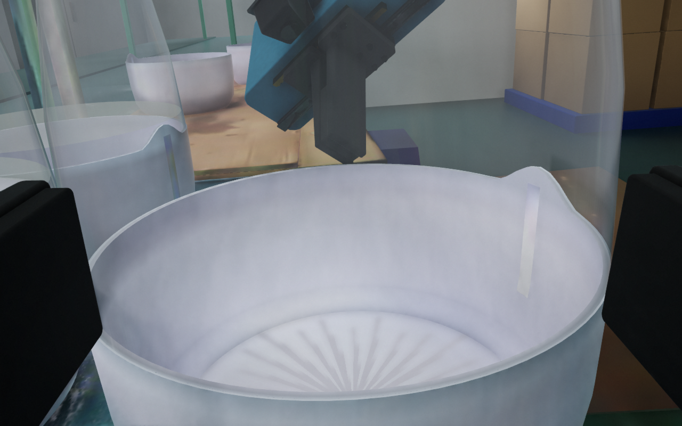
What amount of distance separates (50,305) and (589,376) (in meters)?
0.125

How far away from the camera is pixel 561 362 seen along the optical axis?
11.7cm

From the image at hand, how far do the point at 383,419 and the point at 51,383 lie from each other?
2.45 inches

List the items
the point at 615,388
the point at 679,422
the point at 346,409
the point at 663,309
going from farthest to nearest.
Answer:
1. the point at 615,388
2. the point at 679,422
3. the point at 346,409
4. the point at 663,309

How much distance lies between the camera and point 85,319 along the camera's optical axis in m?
0.071

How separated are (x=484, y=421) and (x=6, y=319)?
3.57 inches

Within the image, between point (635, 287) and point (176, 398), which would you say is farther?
point (176, 398)

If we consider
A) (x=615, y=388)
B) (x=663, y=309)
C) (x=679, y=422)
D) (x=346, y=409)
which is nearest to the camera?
(x=663, y=309)

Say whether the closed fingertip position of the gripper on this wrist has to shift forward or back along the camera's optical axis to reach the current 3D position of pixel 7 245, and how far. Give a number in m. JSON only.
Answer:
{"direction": "back", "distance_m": 0.019}

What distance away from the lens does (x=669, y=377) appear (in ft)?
0.202

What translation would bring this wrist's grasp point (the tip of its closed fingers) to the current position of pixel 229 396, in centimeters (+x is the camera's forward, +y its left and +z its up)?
(3.2, 2.4, -3.0)

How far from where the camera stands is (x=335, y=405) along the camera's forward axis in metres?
0.101

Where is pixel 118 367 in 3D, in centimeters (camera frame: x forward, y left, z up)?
(12.0, 5.1, -3.5)

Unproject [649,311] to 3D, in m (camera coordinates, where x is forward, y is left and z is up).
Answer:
(0.065, -0.038, -0.012)

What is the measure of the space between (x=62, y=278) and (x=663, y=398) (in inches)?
57.28

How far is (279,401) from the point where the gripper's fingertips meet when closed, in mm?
44

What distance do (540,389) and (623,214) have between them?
0.059 metres

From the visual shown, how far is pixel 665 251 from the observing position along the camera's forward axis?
0.062 metres

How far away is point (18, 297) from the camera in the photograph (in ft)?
0.183

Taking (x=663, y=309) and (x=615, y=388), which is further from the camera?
(x=615, y=388)

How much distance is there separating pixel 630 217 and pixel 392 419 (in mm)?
59

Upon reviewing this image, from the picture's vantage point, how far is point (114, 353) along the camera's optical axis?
11.9 cm

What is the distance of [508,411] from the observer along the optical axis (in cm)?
11.2

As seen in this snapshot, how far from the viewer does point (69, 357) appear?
0.217ft

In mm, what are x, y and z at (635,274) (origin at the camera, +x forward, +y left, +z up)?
(68, -38, -8)

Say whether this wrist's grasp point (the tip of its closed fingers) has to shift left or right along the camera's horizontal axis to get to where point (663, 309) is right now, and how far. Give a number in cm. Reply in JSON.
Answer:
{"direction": "right", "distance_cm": 3.6}

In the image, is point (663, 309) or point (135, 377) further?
point (135, 377)
